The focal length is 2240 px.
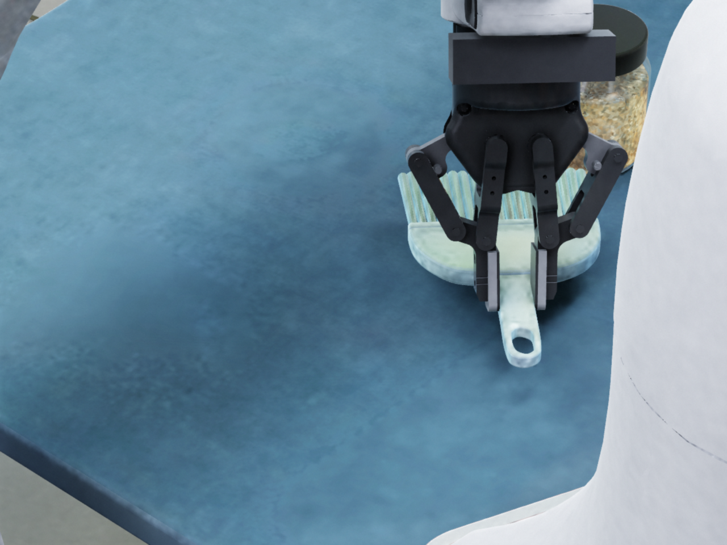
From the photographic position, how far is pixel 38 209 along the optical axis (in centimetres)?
148.6

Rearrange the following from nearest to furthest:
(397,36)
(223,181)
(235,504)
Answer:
(235,504), (223,181), (397,36)

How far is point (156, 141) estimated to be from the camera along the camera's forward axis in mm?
1546

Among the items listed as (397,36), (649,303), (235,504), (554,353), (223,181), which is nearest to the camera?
(649,303)

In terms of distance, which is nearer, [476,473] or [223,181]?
[476,473]

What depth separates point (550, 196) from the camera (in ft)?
4.309

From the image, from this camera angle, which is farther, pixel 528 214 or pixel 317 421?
pixel 528 214

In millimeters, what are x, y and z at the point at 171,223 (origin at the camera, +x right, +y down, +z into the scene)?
(-126, -32, 1472)

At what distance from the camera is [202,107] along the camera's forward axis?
1577mm

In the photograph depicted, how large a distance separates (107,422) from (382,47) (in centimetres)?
43.5

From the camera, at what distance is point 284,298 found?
4.625ft

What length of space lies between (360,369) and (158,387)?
122 mm

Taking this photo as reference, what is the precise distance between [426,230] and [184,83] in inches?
11.44

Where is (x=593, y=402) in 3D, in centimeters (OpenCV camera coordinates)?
(13.7, 7.7, 132.9)

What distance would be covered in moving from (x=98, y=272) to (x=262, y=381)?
0.501ft

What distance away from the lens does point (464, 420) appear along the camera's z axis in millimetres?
1318

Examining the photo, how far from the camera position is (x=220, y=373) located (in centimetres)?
135.4

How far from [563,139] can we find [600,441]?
178 millimetres

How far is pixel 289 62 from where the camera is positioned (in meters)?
1.620

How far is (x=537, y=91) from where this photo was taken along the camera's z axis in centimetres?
127.7

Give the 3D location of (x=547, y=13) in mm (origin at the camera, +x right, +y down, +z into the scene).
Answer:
(100, -141, 1214)

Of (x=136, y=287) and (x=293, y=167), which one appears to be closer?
(x=136, y=287)

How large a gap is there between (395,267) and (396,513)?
223 mm
